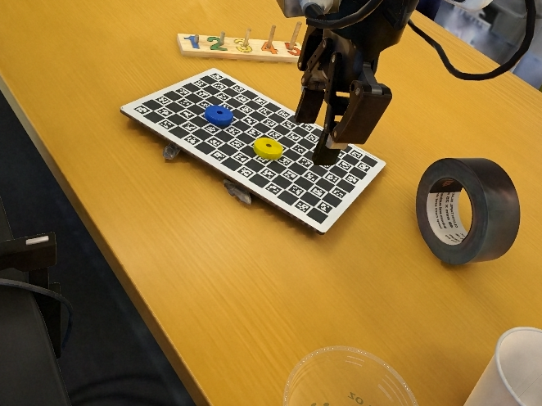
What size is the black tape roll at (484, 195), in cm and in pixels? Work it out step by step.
Physical span ~ 11.6 cm
Edges: (468, 158), (468, 263)
Span in the image = 263 - 158 = 105 px
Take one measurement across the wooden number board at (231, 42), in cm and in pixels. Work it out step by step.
Physical span ~ 19.7 cm
Edges: (177, 42), (295, 42)
Span in the image = 295 - 177 = 118 px
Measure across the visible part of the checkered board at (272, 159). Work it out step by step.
Physical span ~ 30.0 cm
Edges: (153, 93), (351, 203)
Span in the image = sqrt((351 - 153)**2 + (203 - 93)**2) = 227 px
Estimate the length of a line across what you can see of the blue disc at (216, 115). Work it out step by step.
Physical span ~ 3.7 cm
Edges: (204, 115), (233, 115)
Span in the image = 233 - 204 = 29 px
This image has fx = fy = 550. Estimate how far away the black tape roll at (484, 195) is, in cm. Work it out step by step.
Depth = focal length * physical span / span in the image = 550 * 11.6 / 105 = 60.8 cm
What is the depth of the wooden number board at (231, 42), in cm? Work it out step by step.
Depth = focal length * physical span / span in the image = 550 * 19.7 / 118 = 91.8 cm
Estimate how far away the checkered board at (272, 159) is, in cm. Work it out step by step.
Depth = focal length * physical span / span in the image = 550 * 30.0 / 227 = 72.7 cm
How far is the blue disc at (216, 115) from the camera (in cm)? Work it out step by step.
Depth = focal length * physical span / span in the image = 550 * 3.7 / 29 = 70.2 cm
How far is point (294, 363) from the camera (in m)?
0.496
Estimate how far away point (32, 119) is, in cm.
65.3
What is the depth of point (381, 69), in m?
0.995
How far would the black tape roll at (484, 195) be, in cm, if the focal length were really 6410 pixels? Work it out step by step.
Depth = focal length * physical span / span in the image = 6410 * 11.6 / 105 = 708.2 cm
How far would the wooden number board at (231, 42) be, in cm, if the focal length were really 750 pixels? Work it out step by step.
Depth = focal length * physical span / span in the image = 750 * 19.7 / 118 = 125.2 cm
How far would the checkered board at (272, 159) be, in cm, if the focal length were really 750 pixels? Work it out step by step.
Depth = focal length * physical span / span in the image = 750 * 30.0 / 227 = 99.1 cm
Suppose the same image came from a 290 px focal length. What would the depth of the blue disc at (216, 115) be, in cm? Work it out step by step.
Depth = focal length * physical span / span in the image = 290 * 3.7 / 29 = 37.0 cm
